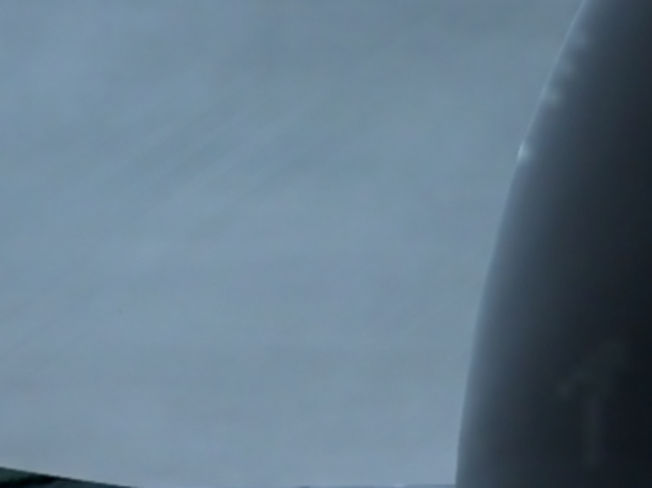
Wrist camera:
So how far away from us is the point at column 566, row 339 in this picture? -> approx. 83 mm
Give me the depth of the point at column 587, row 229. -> approx. 84 mm
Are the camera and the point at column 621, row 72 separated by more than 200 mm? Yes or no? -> no
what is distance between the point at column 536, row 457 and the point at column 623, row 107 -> approx. 15 mm
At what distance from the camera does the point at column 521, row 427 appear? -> approx. 88 mm
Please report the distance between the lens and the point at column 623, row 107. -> approx. 84 mm
